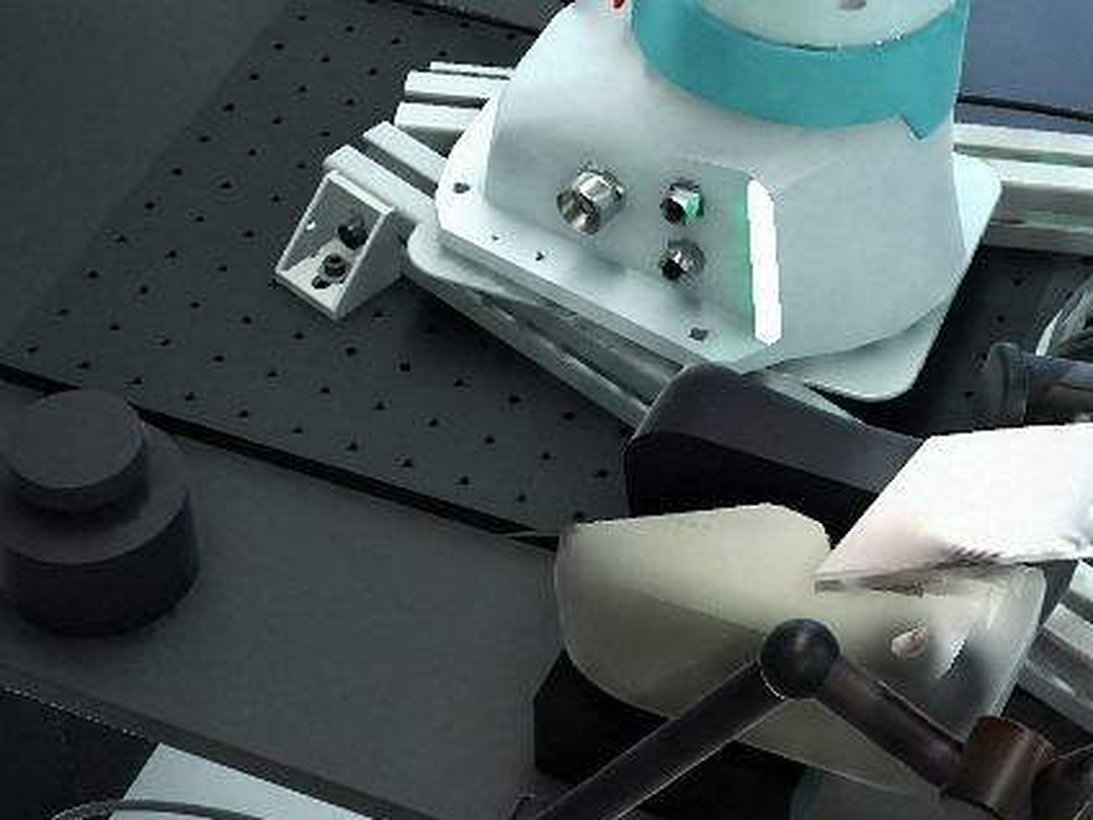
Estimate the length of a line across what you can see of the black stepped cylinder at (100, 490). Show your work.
Actual span ~ 9.6 cm
Edge pixels: (100, 391), (100, 636)
Apparent span = 636 - 391 = 245 px
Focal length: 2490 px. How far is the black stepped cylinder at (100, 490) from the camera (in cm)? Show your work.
Distance = focal length * actual span / apparent span = 2490 * 9.6 / 245 = 97.6 cm
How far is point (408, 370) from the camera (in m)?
1.071
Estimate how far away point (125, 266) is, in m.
1.106
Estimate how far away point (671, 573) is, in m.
0.815
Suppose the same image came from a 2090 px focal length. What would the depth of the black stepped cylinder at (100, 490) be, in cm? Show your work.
Distance = focal length * actual span / apparent span = 2090 * 9.6 / 245 = 81.9 cm
